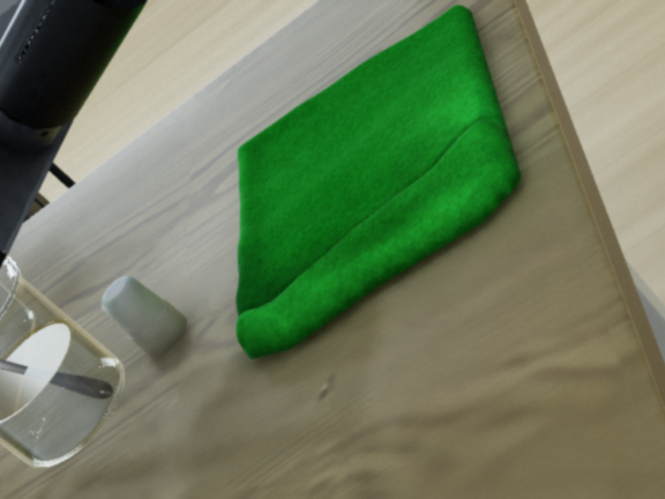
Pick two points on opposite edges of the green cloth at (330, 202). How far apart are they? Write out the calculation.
Actual size ~ 16.2 cm
Opposite edges: (237, 264), (496, 94)
Size in the image = sqrt((496 - 237)**2 + (264 - 94)**2) = 310 px
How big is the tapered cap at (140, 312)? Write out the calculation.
Actual size ~ 4.6 cm
Opposite edges: (110, 285), (175, 344)
Size in the image = sqrt((175 - 110)**2 + (344 - 285)**2) = 88 px
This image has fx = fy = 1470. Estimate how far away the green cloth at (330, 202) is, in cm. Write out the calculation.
Distance from the camera = focal length * actual size / size in the image = 1470 * 16.2 / 310 = 76.8 cm
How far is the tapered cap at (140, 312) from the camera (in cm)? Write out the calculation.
Distance from the camera = focal length * actual size / size in the image = 1470 * 4.6 / 88 = 76.8 cm
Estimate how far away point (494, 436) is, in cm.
57.0
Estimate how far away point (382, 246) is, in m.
0.69
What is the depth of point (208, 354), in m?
0.76
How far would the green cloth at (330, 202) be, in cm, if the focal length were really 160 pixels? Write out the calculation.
Distance from the camera = focal length * actual size / size in the image = 160 * 16.2 / 310 = 8.4 cm
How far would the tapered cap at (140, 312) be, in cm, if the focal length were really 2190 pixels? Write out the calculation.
Distance from the camera = focal length * actual size / size in the image = 2190 * 4.6 / 88 = 114.5 cm
